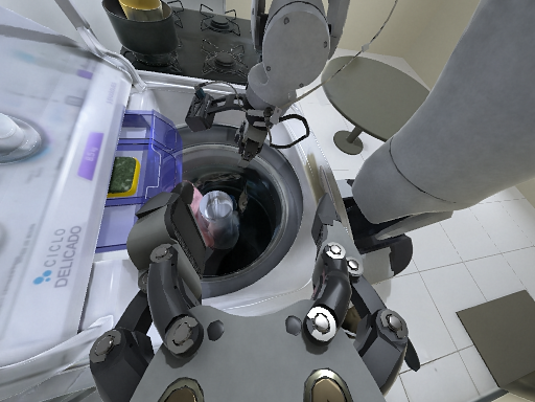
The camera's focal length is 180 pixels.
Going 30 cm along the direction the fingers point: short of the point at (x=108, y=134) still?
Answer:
no
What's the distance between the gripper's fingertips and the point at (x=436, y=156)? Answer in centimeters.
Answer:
The point at (x=436, y=156) is located 37.2 cm from the end effector's fingertips.
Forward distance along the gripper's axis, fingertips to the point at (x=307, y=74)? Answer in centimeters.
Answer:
The point at (x=307, y=74) lies ahead of the gripper tips, along the gripper axis, by 15.8 cm.
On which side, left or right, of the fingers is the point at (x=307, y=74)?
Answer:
The point at (x=307, y=74) lies to the gripper's right.
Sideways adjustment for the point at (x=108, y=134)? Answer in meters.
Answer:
The arm's lateral step to align the jaws with the point at (x=108, y=134) is 0.238 m to the left.
